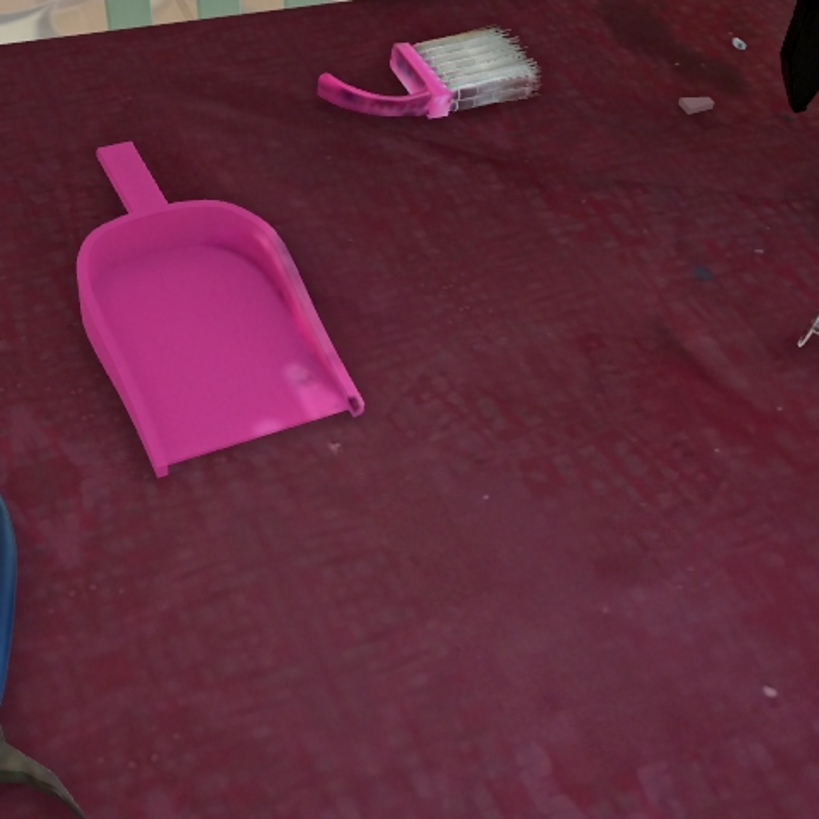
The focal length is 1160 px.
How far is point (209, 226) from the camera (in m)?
0.48
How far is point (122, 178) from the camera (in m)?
0.48
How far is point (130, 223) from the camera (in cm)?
46.6
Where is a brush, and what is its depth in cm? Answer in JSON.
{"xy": [445, 64], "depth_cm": 55.9}
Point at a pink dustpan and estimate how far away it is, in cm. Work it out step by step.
Pixel: (233, 320)
Edges: (94, 349), (288, 251)
Apparent size = √((288 − 94)² + (349 − 251)²) = 217 px
Physical size ≈ 8.7 cm
Depth = focal length × physical size ÷ apparent size = 1160 × 8.7 ÷ 217 = 46.5 cm
